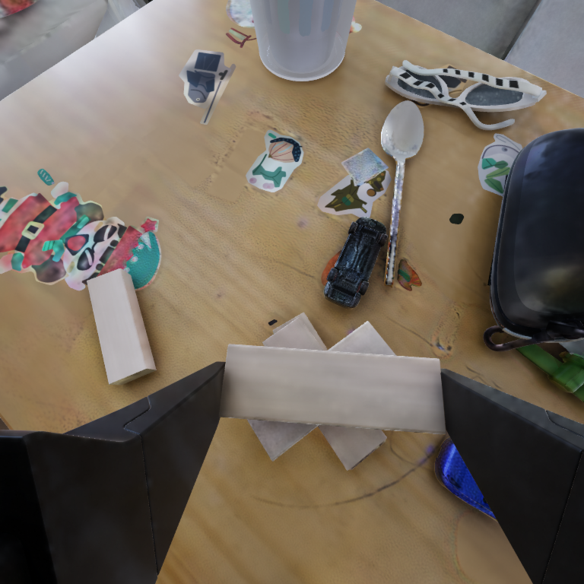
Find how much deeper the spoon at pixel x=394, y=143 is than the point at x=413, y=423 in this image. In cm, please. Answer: 15.8 cm.
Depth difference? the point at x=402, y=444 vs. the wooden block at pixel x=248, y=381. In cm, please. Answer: 8.1 cm.
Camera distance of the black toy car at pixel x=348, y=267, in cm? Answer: 19.9 cm.
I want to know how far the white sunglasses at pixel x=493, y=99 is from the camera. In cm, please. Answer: 25.8 cm.
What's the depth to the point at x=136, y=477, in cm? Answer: 5.7 cm.
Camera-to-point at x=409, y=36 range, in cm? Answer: 30.2 cm.
